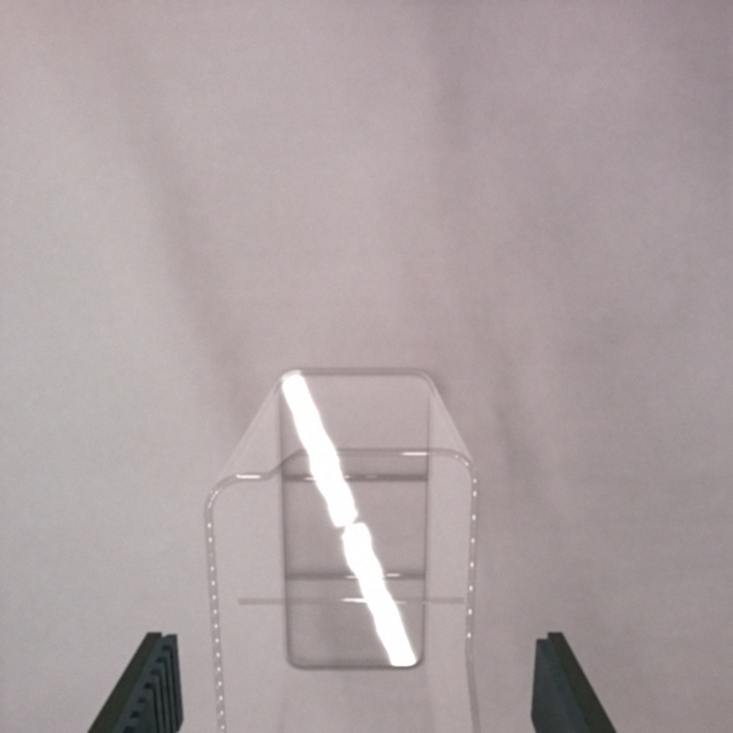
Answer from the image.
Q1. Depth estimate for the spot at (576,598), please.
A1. 25.5 cm

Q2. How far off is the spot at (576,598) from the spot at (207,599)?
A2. 14.7 cm

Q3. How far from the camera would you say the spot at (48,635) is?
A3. 25.7 cm

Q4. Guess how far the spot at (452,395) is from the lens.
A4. 23.5 cm

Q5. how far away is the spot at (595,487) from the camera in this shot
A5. 24.3 cm

